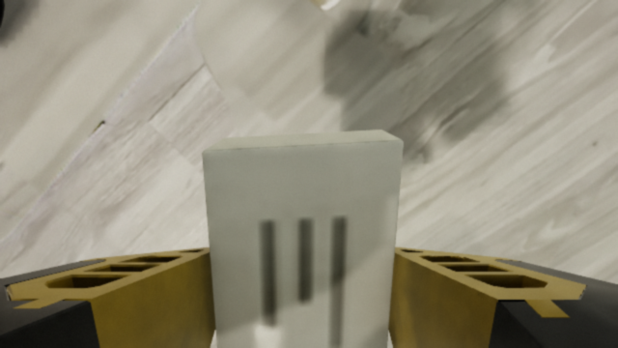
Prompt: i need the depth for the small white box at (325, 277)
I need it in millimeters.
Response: 89 millimeters

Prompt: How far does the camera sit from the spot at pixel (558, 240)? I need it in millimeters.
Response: 380 millimeters

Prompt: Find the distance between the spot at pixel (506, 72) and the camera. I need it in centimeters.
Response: 32.4 centimeters

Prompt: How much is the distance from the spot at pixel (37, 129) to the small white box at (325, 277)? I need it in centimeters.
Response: 38.0 centimeters

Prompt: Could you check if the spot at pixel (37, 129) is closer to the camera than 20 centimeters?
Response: no

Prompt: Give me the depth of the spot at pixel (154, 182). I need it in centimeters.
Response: 35.0 centimeters

